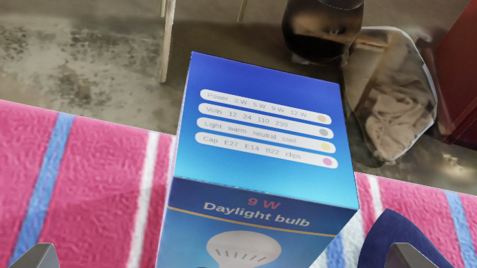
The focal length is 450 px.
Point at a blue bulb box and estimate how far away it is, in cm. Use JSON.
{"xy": [264, 214], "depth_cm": 17.3}
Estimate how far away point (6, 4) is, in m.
1.480
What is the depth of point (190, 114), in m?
0.177
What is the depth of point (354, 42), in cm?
156.3
